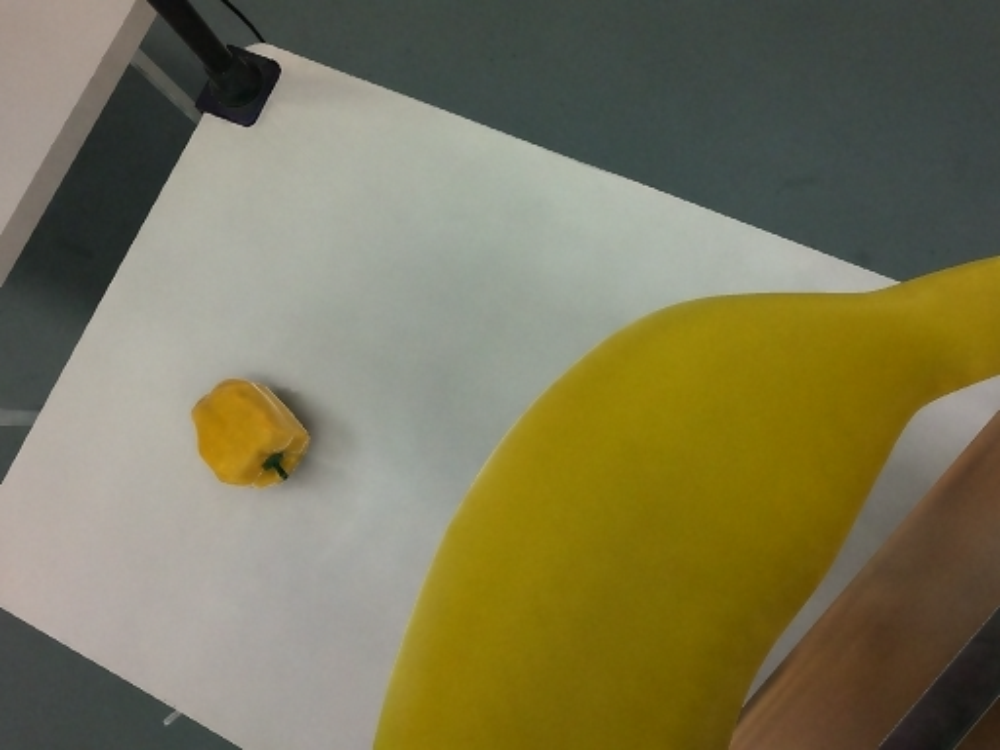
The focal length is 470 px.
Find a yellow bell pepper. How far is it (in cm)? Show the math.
Pixel: (243, 424)
Edge pixels: (209, 392), (284, 480)
Span in the image = √((284 − 209)² + (480 − 392)²) = 116 px
Actual span ≈ 9.5 cm
Depth = focal length × actual span / span in the image = 470 × 9.5 / 116 = 38.5 cm
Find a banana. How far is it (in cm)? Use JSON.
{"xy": [583, 567], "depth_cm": 4.4}
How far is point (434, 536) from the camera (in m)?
0.414
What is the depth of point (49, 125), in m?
0.498
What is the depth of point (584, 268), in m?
0.435
